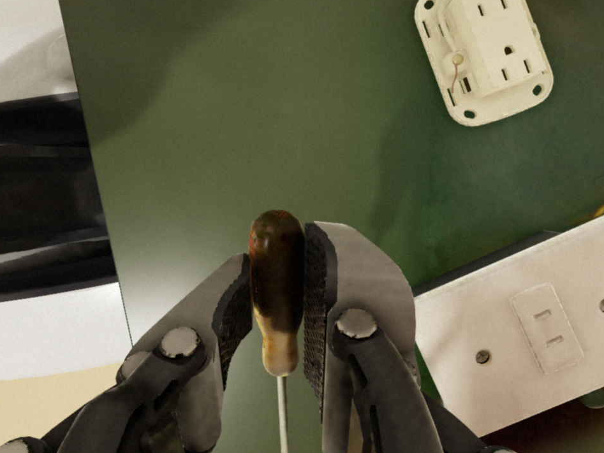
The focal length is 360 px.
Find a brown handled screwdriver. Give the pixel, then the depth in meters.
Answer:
(276, 265), 0.109 meters

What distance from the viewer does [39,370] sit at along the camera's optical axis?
0.62 metres

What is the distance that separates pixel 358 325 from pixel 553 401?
0.542ft

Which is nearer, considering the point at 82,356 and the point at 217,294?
the point at 217,294

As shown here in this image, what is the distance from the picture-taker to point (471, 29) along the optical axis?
192 mm

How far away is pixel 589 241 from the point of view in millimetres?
171

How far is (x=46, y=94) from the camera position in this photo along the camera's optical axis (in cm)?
54.9

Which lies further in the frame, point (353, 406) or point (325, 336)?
point (325, 336)

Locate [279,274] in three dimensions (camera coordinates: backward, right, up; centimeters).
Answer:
(-11.1, -0.7, -1.4)

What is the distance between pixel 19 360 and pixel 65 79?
1.525 feet

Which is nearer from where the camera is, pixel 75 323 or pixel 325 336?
pixel 325 336

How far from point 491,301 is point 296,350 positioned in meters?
0.10

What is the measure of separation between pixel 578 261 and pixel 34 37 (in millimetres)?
767

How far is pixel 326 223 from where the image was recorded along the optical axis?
0.325 feet

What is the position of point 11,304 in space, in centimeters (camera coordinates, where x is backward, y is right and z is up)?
(-58.0, -46.1, -12.3)

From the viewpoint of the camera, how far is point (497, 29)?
7.52 inches

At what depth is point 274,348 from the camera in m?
0.13

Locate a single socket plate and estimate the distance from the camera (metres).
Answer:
[485,362], 0.184 metres

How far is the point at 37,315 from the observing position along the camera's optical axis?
58.3 centimetres
